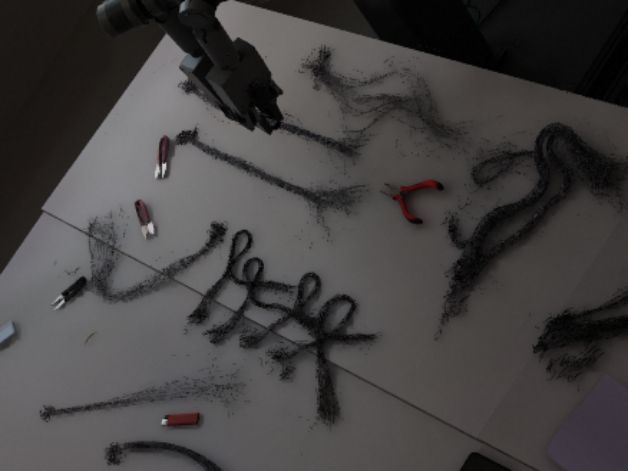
What's the range from the camera to the spot at pixel [389, 323] (feet)? Number only.
6.7

What's the range from the camera to the spot at pixel [139, 297] (feet)? Number only.
7.8

What's the range from the camera to the spot at pixel [29, 274] (feet)? Number only.
8.4

What's the range from the camera to the spot at pixel [109, 145] (feet)? Number only.
8.6

What's the range from the camera to the spot at pixel [33, 188] (feet)? Number only.
12.8

What's the range from the camera to the spot at pixel [152, 247] (feet)? Number only.
7.9

What distance separates the spot at pixel [506, 53] from the camera (feet)? Number only.
8.6

